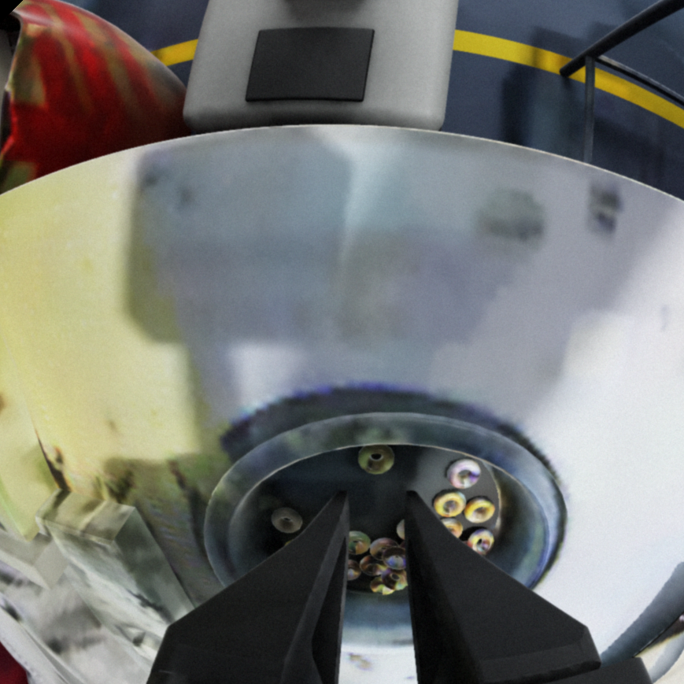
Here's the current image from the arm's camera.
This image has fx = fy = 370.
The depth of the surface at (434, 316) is 7.5cm.
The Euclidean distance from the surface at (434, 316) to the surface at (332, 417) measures 3.2cm.
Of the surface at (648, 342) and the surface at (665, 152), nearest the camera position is the surface at (648, 342).
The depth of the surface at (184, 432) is 8.9cm.
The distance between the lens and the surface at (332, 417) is 8.4cm.
